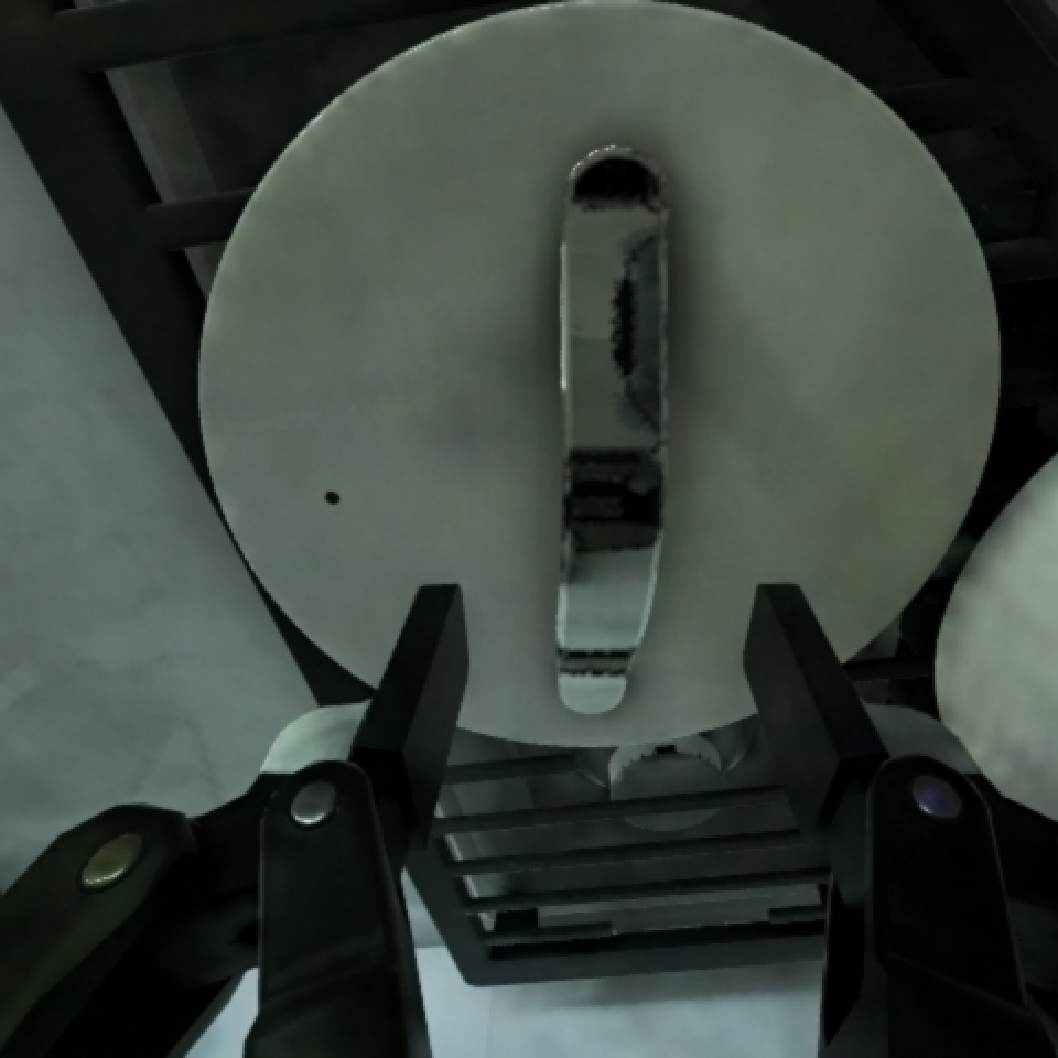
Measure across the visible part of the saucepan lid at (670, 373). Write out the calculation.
Physical size ≈ 18.8 cm
Edges: (198, 373), (1000, 373)
Apparent size = 1000 - 198 = 802 px
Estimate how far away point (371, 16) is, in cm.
12.1
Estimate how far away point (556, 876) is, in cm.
36.9
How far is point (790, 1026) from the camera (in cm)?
35.6
